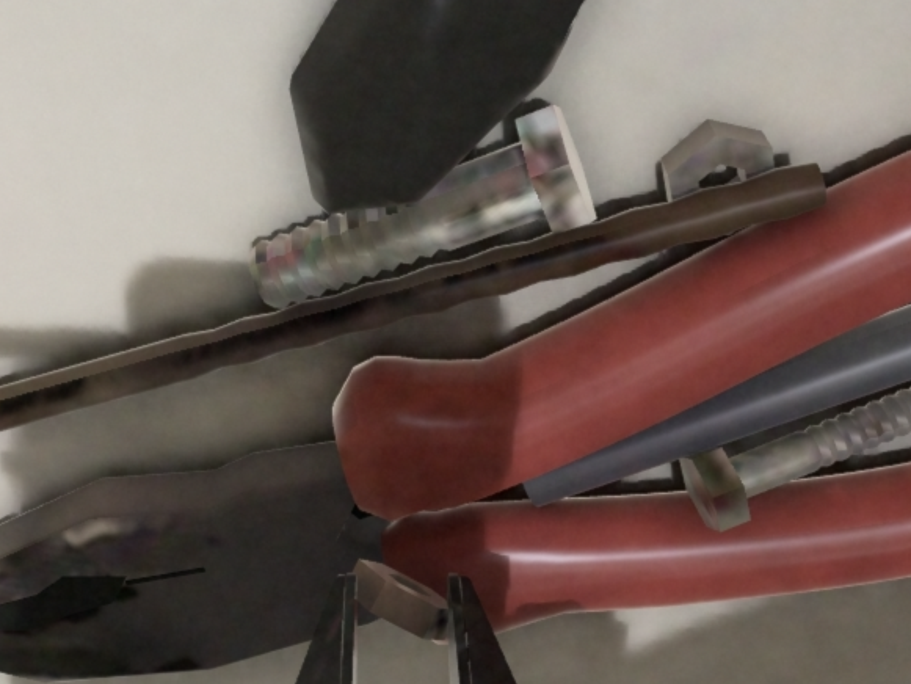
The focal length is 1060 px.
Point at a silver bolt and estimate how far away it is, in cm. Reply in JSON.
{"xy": [439, 217], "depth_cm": 10.9}
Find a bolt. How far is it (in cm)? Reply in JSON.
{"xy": [726, 487], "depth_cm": 12.7}
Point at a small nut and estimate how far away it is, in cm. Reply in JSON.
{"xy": [391, 585], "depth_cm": 12.1}
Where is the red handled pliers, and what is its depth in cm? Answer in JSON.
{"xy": [427, 444], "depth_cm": 12.3}
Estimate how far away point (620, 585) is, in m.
0.137
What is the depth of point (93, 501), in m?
0.138
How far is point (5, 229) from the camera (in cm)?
12.1
